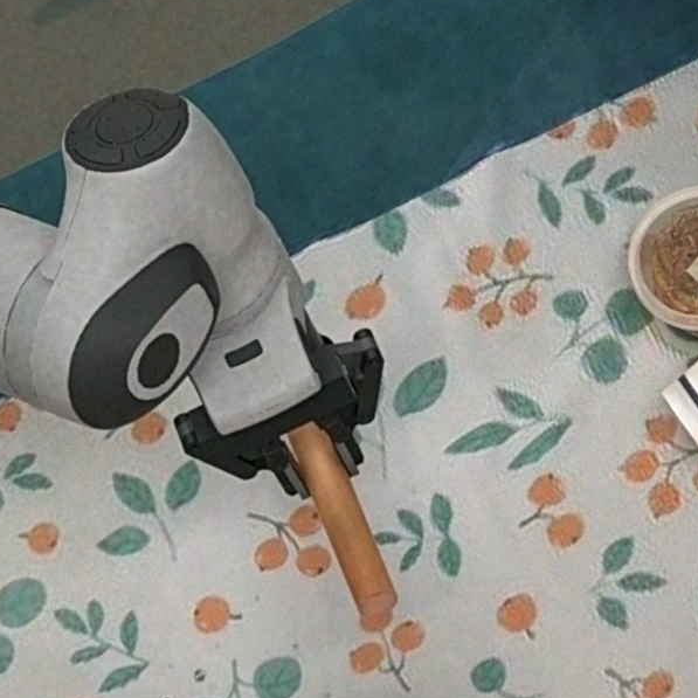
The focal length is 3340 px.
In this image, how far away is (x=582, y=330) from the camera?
7.015 feet

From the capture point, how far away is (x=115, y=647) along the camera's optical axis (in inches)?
83.90

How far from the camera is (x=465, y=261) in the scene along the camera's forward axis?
7.140 ft

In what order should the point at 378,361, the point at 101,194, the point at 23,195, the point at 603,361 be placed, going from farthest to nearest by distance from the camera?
the point at 23,195
the point at 603,361
the point at 378,361
the point at 101,194

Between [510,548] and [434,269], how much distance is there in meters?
0.202

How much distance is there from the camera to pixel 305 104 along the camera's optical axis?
88.54 inches

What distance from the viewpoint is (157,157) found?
1.771 metres

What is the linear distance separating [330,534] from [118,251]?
0.310m

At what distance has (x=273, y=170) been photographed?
2.236 meters

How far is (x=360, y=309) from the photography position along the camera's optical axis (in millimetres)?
2181

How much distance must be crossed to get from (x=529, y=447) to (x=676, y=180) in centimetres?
20.3

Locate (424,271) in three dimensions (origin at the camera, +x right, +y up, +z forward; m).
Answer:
(0.050, 0.050, 2.180)

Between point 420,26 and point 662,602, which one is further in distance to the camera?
point 420,26

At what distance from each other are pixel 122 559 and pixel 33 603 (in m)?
0.064

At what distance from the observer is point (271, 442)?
6.538 feet

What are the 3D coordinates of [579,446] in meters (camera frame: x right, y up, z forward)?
(0.146, -0.061, 2.109)

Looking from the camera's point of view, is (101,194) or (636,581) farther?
(636,581)
